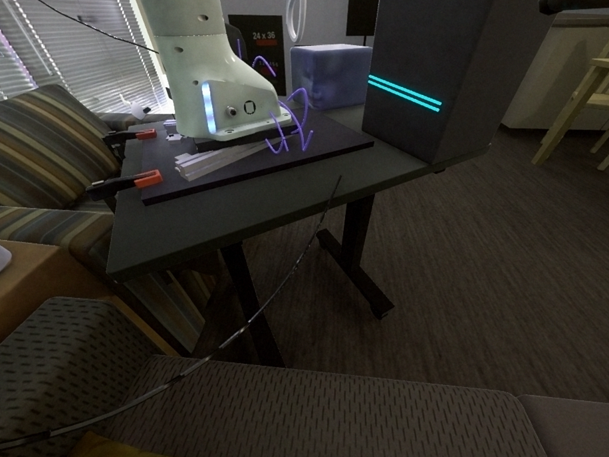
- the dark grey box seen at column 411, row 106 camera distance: 42 cm
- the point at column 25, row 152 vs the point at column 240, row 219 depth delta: 43 cm
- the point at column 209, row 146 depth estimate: 40 cm
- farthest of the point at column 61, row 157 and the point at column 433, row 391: the point at column 61, row 157
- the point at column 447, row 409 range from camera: 39 cm
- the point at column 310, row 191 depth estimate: 37 cm
